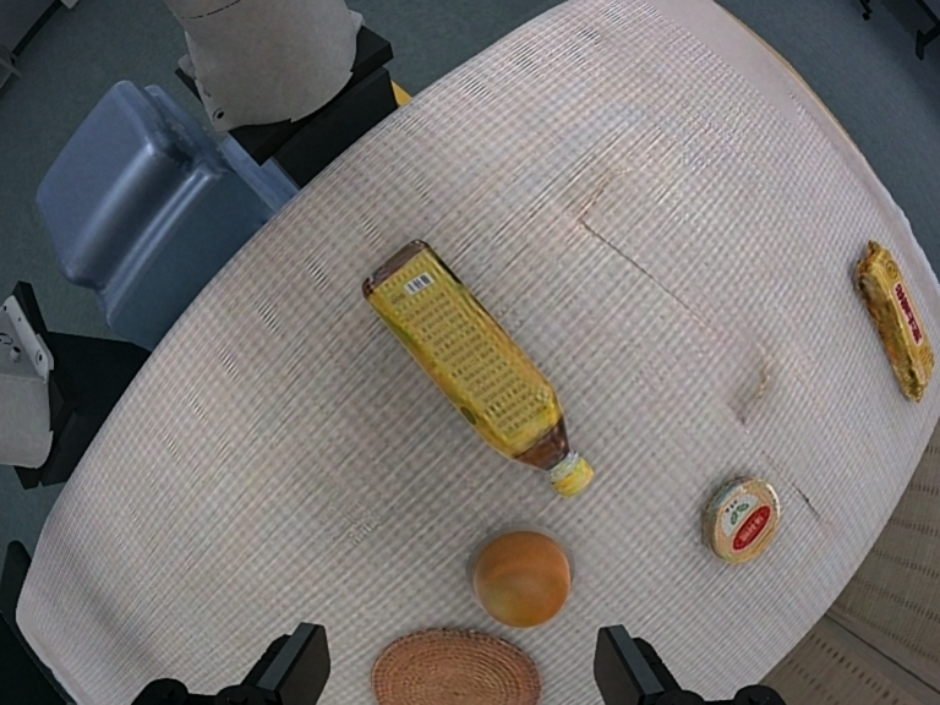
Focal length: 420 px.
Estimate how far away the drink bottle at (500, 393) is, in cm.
28.5
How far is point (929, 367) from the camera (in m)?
0.286
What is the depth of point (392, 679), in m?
0.301
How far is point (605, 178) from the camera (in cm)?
33.6
